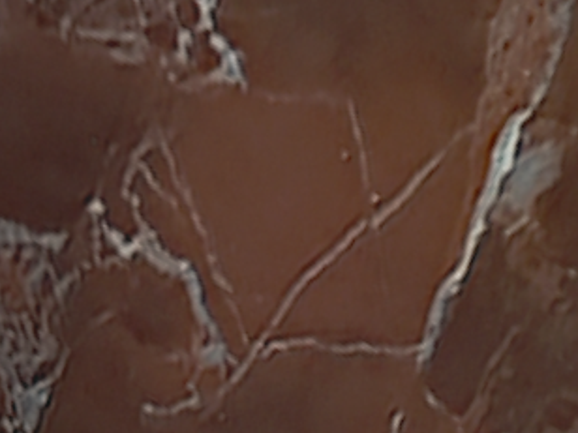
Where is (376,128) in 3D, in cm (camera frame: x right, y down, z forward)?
(1.3, -1.3, 20.3)

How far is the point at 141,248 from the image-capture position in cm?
21.8

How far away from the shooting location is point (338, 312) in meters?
0.211

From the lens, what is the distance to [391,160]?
20.3 centimetres

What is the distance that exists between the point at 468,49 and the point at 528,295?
3.8cm

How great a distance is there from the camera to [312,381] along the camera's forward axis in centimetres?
21.5

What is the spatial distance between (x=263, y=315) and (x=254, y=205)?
0.060 feet

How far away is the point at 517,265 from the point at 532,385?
1.9cm

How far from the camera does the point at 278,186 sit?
0.687 ft

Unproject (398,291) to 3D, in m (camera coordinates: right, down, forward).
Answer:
(0.017, 0.012, 0.207)

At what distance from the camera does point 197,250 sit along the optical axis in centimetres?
21.6

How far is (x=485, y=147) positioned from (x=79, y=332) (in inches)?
2.99

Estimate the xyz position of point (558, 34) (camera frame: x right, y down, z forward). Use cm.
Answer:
(3.9, -2.6, 19.2)

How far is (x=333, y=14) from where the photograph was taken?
0.660 ft

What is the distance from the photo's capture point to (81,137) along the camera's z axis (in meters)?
0.217

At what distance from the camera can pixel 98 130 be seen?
216mm

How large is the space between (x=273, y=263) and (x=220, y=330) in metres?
0.015
